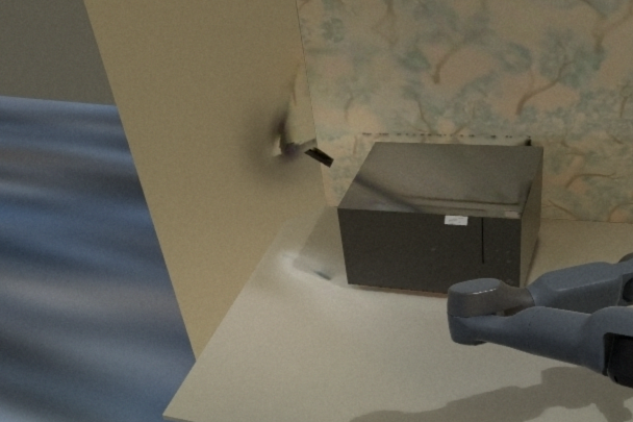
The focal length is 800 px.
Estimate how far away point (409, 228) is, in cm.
211.7
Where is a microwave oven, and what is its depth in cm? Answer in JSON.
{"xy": [401, 197], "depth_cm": 214.6}
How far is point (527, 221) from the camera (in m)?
2.08
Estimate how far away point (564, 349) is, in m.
1.33
